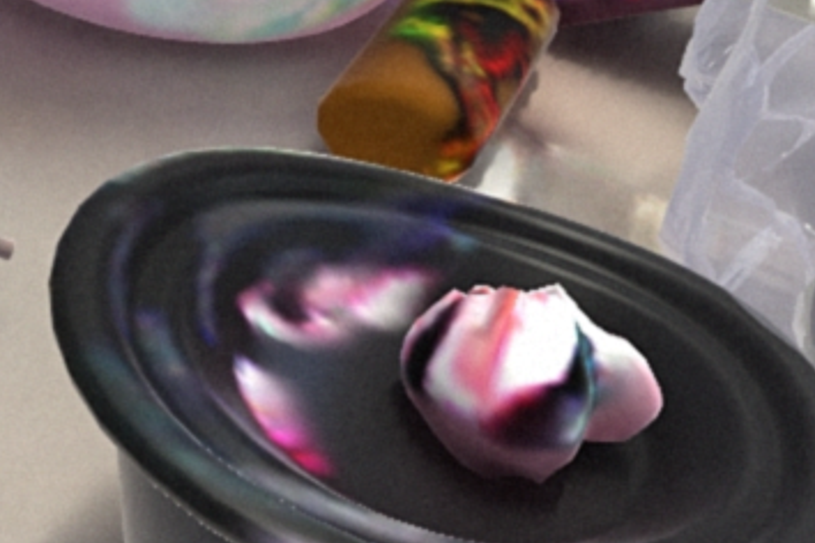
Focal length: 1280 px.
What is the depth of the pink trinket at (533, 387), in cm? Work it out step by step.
Physical span: about 2.9 cm
Opposite edges: (462, 292), (577, 446)
Apparent span = sqrt((577 - 462)^2 + (446 - 292)^2) = 192 px
Depth = focal length * physical span / apparent span = 1280 * 2.9 / 192 = 19.3 cm
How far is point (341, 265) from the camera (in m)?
0.22
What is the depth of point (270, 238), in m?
0.21
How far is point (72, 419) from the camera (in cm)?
25.4
